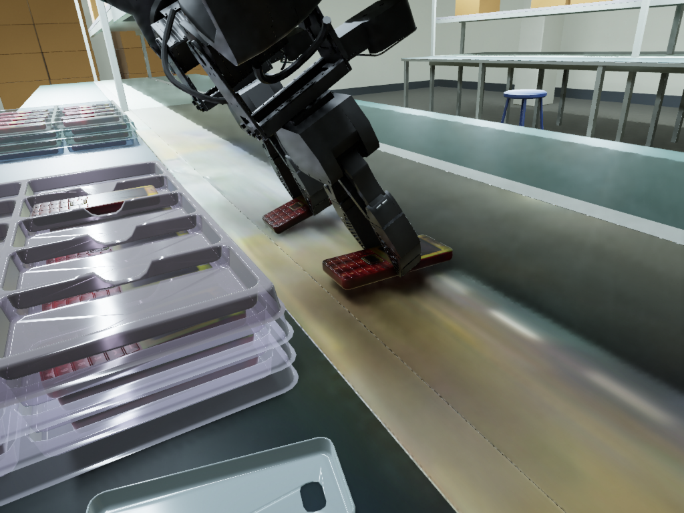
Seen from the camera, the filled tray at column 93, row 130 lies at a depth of 120.2 cm.
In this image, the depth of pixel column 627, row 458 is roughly 27.7 cm.
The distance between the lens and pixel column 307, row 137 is 37.0 cm.
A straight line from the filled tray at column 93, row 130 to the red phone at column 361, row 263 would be 103.2 cm long.
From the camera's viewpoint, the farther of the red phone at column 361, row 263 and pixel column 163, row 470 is the red phone at column 361, row 263.
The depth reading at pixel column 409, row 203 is 71.9 cm.
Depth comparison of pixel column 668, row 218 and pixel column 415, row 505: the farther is pixel column 668, row 218.
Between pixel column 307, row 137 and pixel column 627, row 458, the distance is 30.5 cm.
